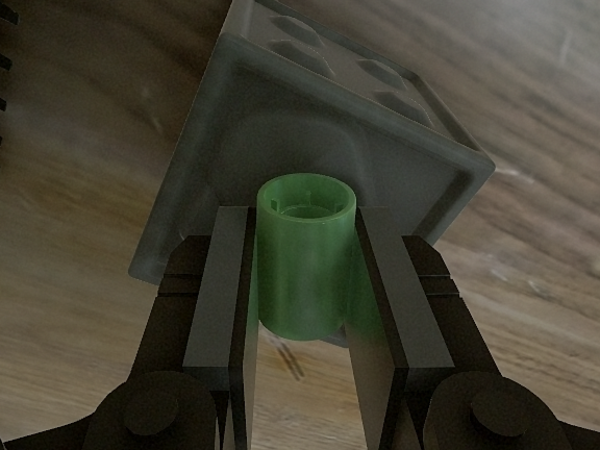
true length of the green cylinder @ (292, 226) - 2.8 cm
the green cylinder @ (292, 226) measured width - 1.5 cm
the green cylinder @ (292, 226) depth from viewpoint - 7.0 cm
